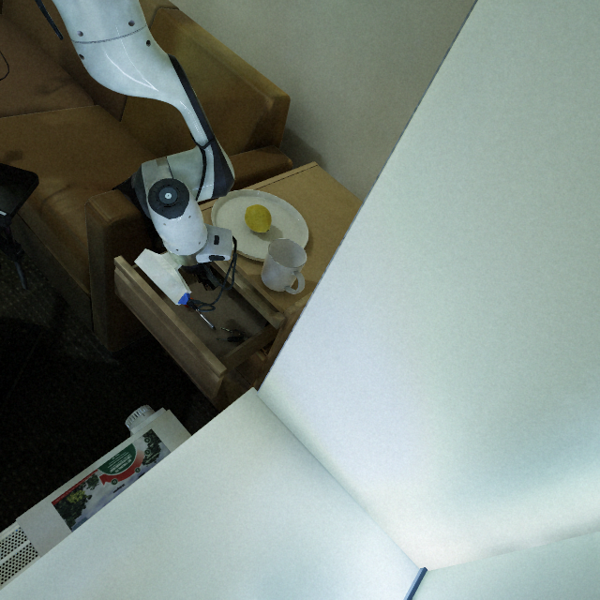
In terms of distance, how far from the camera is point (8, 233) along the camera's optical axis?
888mm

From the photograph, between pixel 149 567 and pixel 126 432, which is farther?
pixel 126 432

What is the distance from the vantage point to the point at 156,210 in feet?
2.30

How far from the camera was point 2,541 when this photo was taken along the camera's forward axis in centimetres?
68.3

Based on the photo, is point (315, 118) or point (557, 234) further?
point (315, 118)

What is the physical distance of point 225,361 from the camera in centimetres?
96.3

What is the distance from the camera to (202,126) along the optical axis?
72.7cm

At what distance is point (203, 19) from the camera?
169.8cm

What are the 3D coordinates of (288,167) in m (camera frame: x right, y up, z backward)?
(-0.041, 0.462, -1.467)

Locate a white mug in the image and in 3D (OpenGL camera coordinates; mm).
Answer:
[287, 255], at (-31, 108, -1019)

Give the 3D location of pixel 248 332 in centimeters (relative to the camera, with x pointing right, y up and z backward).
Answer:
(-13.7, -8.7, -112.7)

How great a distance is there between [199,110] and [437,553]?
0.80m

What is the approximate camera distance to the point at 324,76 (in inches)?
57.71

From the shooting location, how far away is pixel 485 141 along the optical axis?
34.2 cm

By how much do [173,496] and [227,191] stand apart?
540mm

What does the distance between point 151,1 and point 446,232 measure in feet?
5.28

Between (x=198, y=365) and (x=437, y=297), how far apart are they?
66.1 cm

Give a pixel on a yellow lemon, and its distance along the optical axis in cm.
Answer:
(262, 217), 106.5 cm

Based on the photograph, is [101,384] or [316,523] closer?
[316,523]
